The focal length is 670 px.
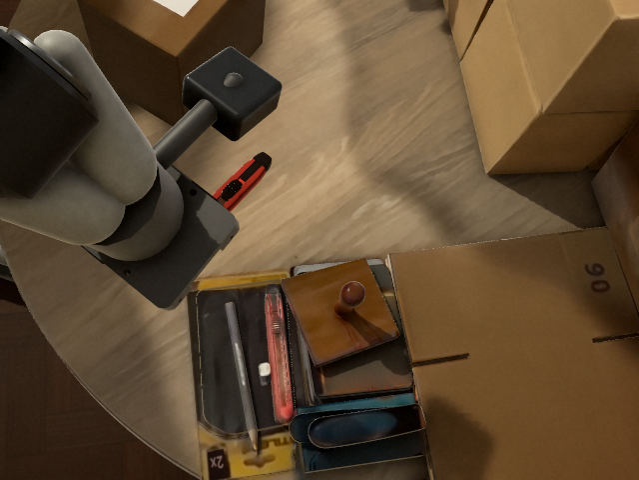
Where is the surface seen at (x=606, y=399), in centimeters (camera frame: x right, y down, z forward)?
(26.4, 14.7, 61.4)

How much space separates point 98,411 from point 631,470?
1011mm

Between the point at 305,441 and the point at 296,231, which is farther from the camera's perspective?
the point at 296,231

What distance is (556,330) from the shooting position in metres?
0.634

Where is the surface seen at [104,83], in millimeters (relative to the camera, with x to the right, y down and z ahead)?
(-94, -69, 293)

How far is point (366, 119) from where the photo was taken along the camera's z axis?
730mm

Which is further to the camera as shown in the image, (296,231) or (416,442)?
(296,231)

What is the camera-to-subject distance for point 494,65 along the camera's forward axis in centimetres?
68.3

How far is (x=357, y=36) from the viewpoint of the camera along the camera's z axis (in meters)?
0.772

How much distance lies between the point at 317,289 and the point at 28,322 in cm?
95.1

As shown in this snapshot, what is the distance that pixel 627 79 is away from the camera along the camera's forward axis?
0.565 meters

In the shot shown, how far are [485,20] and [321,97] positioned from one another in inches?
7.45

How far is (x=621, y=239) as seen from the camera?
68.8cm

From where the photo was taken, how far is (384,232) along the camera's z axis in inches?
26.77

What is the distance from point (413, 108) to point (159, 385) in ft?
1.312

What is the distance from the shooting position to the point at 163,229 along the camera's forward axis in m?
0.347
